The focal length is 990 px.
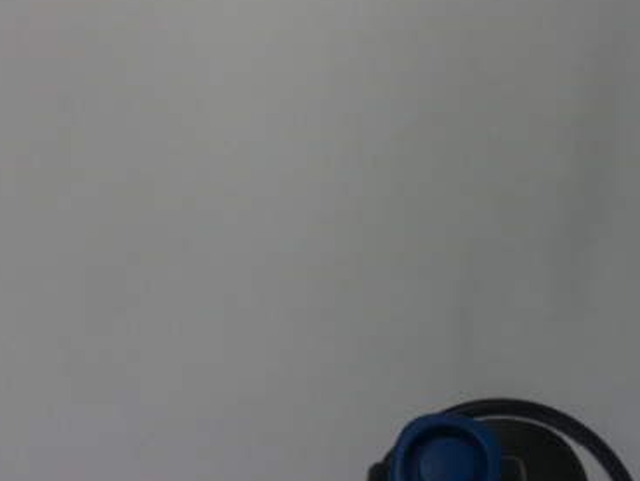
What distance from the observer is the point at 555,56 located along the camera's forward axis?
0.42m

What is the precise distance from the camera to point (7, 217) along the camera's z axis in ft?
1.46

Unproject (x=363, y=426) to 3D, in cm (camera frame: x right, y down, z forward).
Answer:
(1.8, 7.7, 40.9)

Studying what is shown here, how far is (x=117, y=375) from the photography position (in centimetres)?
42.7

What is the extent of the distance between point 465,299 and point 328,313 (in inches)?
2.28

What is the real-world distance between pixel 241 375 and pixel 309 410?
0.03m

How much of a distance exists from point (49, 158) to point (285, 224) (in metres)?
0.11

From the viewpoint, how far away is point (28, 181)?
0.45 meters

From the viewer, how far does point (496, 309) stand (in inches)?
16.02

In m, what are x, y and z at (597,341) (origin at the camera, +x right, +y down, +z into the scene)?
(0.115, 0.042, 0.399)

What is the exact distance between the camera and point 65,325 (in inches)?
17.06

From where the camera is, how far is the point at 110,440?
0.42m

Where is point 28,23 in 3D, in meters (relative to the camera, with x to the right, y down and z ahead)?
(-0.127, -0.096, 0.455)

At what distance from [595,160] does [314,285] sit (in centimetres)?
13.1

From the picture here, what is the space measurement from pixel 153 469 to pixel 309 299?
0.310 ft

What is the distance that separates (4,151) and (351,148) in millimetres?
151

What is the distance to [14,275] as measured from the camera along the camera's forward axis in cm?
44.0

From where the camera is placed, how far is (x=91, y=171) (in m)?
0.44
